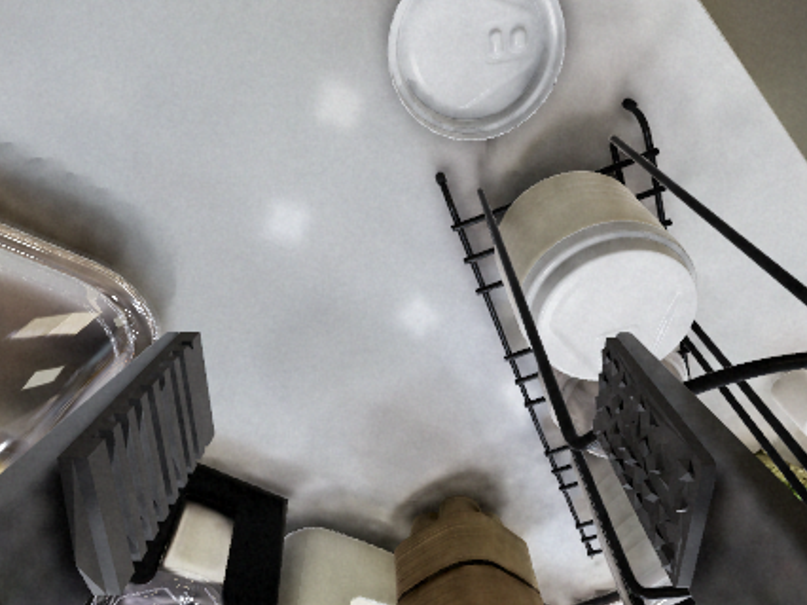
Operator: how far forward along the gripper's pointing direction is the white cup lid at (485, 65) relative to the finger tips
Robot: 8.8 inches
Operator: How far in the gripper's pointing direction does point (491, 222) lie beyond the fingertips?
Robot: 6.6 inches
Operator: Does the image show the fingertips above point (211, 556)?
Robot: yes
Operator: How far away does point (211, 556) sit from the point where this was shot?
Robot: 16.1 inches
